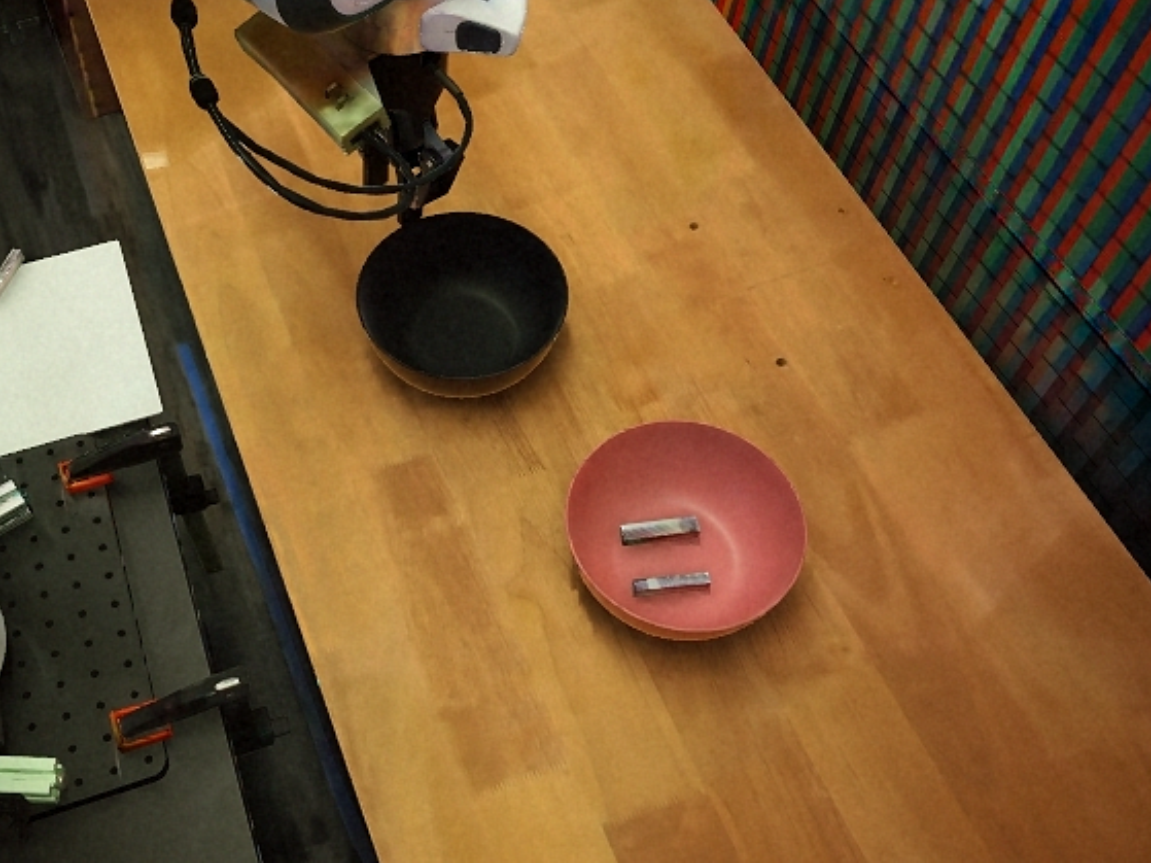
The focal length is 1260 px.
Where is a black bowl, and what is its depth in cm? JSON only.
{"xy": [449, 340], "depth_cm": 106.1}
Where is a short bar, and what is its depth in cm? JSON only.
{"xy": [682, 530], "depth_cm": 94.6}
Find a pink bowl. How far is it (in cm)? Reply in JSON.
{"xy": [664, 472], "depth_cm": 97.0}
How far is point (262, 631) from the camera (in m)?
1.718
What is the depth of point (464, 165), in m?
1.173
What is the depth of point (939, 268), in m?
1.417
